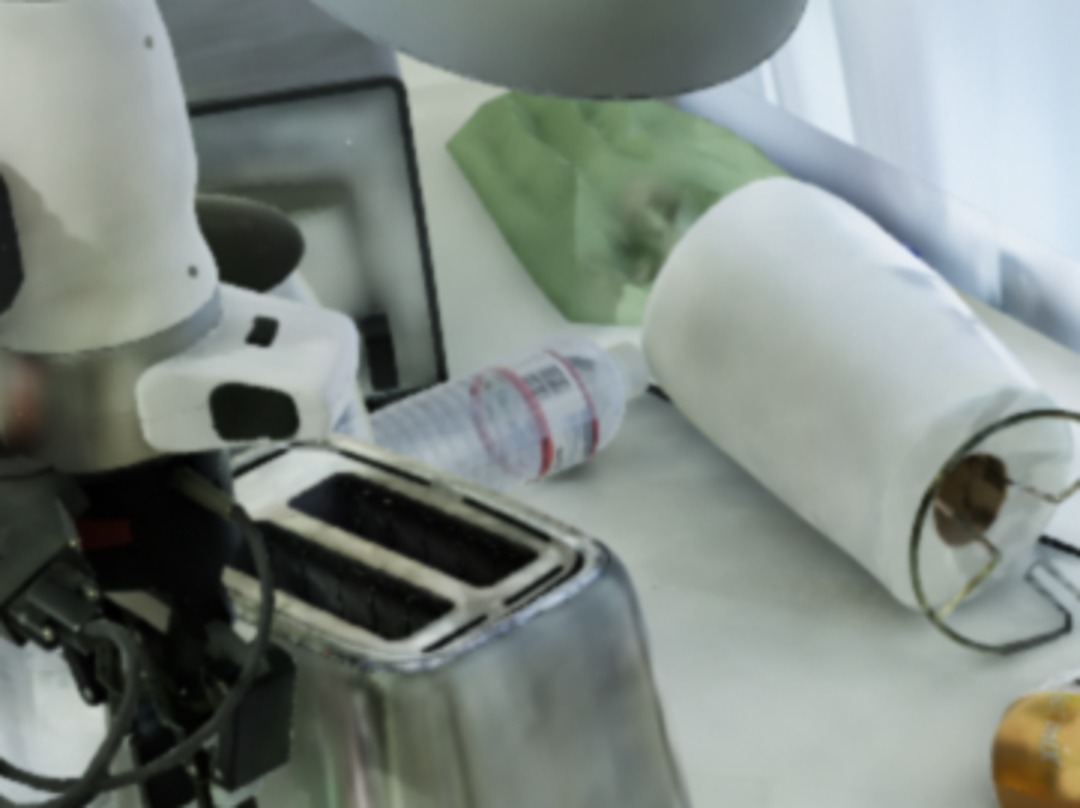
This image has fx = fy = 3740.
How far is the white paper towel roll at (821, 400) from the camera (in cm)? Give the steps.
True size ≈ 14.0 cm
Edges: (755, 478), (933, 270)
Size in pixels = √((933 - 755)² + (478 - 270)²) = 274 px
Distance = focal length × true size / size in pixels = 3740 × 14.0 / 274 = 191.1 cm
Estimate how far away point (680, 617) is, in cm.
186.3
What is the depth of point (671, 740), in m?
1.576
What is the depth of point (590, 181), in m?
2.224
